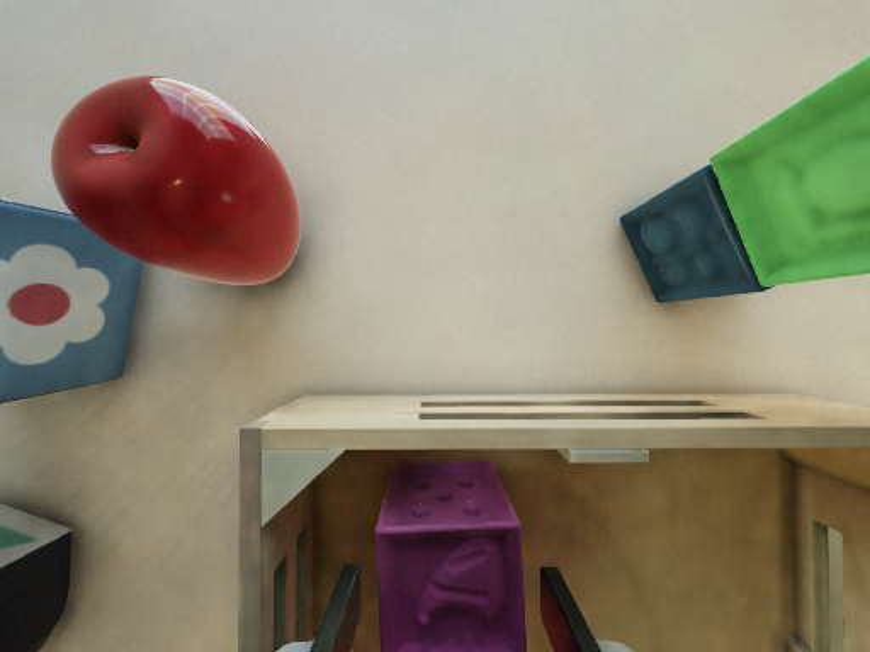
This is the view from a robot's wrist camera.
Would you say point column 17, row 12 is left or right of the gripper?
Left.
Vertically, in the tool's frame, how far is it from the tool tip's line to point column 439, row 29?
Up by 27.7 cm.
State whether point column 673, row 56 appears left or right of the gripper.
Right.
